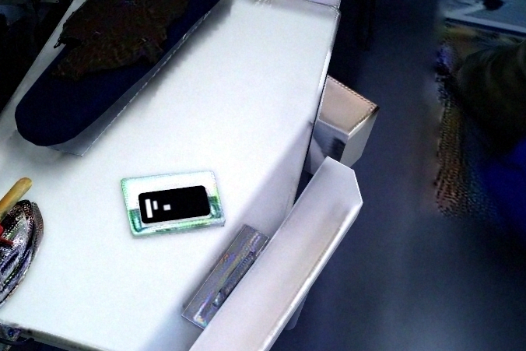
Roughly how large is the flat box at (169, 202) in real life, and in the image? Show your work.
Physical span ≈ 21.4 cm
Opposite edges: (126, 207), (220, 197)
Apparent span = √((220 − 126)² + (207 − 197)²) = 95 px
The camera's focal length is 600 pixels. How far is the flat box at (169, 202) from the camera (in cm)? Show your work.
Depth = focal length × physical span ÷ apparent span = 600 × 21.4 ÷ 95 = 135.2 cm
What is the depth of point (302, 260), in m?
1.237
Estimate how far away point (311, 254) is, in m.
1.245
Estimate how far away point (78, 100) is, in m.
1.333
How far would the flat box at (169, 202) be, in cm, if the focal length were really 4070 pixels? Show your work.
Depth = focal length × physical span ÷ apparent span = 4070 × 21.4 ÷ 95 = 916.8 cm
